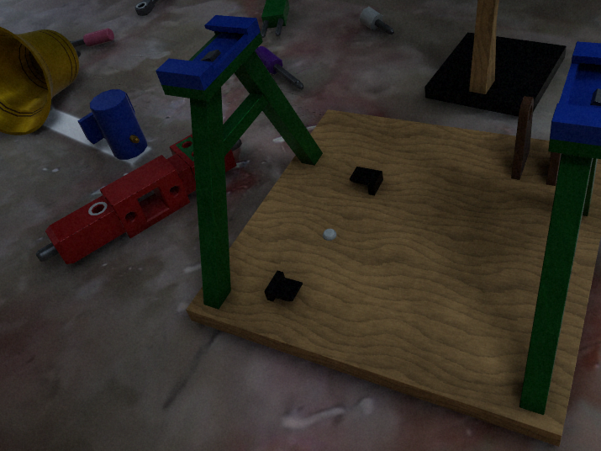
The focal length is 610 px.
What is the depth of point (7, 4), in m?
0.742
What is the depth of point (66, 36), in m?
0.643
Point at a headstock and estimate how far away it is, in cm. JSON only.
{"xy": [113, 203], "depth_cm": 37.7}
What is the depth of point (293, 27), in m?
0.570
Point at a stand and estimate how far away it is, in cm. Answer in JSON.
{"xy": [491, 60], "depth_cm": 41.4}
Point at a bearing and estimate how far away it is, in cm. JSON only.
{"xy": [106, 110], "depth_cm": 43.0}
